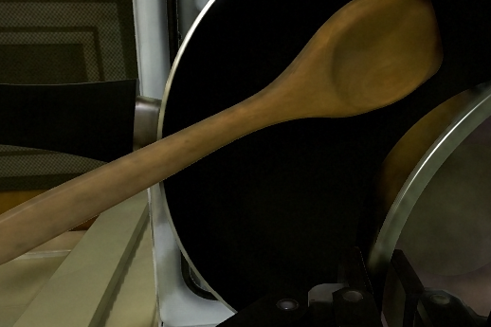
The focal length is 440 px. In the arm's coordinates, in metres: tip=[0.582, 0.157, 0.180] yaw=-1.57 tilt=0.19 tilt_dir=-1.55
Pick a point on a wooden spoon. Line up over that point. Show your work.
Wooden spoon: at (354, 43)
Going straight down, the gripper lands at: (295, 180)
Offset right in the picture: about 0.030 m
Offset up in the picture: about 0.090 m
Picture right, in the arm's axes = (cos(yaw), sin(yaw)) = (cos(-1.57), sin(-1.57)) = (0.001, -1.000)
Picture up, in the arm's axes = (-sin(yaw), cos(yaw)) = (1.000, 0.001)
Move = offset right * picture right + offset up * picture up = 0.030 * (0.001, -1.000) + 0.090 * (1.000, 0.001) = (0.090, -0.030) m
Target = tip + move = (0.582, 0.157) + (0.090, -0.030) = (0.672, 0.127) m
Length of the move = sqrt(0.090^2 + (-0.030)^2) = 0.095 m
Already lined up (within 0.02 m)? 0.095 >= 0.02, so no
